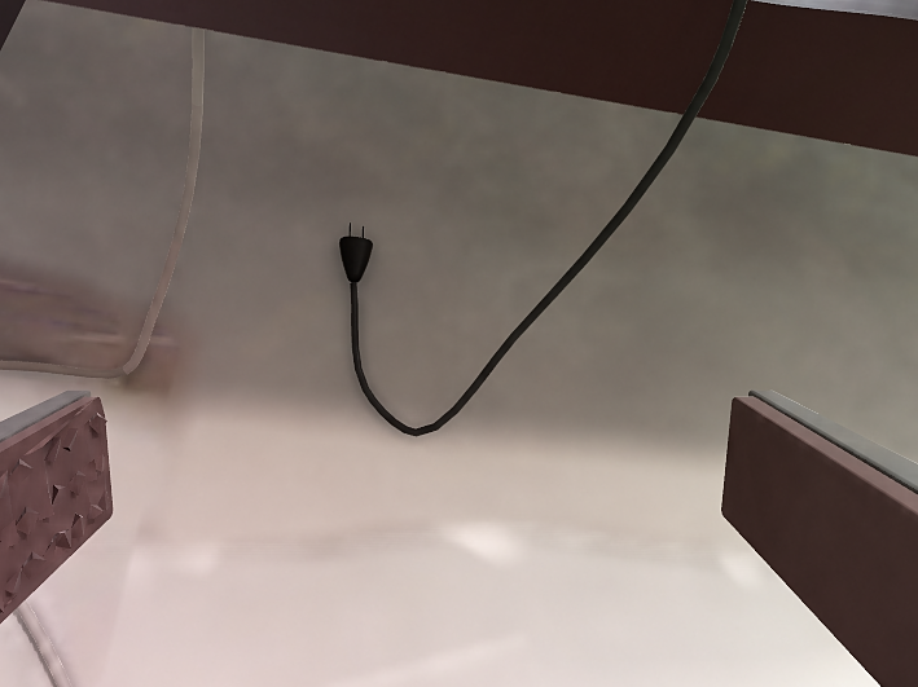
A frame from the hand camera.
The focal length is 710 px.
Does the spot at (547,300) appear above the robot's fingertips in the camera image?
Yes.
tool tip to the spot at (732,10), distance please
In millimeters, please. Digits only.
320
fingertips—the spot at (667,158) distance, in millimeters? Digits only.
334
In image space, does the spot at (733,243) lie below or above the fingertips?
Above.
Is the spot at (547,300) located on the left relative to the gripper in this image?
No.
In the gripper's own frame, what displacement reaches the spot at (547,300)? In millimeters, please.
right: 77 / down: 24 / forward: 368
